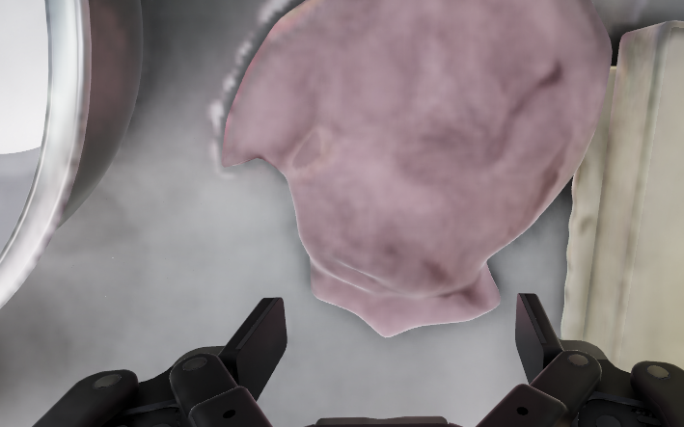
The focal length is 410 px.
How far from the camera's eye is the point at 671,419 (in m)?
0.08

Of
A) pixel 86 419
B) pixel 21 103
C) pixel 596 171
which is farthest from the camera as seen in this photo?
pixel 21 103

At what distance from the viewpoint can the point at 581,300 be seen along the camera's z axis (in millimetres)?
167

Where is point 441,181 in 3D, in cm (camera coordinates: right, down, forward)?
(3.8, -1.2, 14.4)

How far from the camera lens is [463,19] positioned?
120mm

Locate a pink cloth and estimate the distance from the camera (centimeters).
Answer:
(379, 100), 14.6 centimeters

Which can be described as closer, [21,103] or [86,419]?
[86,419]

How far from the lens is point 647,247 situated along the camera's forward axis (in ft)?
0.40

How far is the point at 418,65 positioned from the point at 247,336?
10.2cm

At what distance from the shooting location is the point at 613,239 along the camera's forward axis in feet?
0.45

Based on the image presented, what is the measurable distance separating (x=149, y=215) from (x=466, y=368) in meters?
0.16

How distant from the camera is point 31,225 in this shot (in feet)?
0.40

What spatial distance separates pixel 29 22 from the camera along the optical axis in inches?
7.60

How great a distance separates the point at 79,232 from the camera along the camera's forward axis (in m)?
0.22

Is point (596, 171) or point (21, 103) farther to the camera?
point (21, 103)

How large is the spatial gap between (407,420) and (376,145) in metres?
0.09

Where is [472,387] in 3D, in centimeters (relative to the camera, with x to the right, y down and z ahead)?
(6.8, 8.6, 19.8)

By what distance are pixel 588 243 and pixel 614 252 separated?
21 millimetres
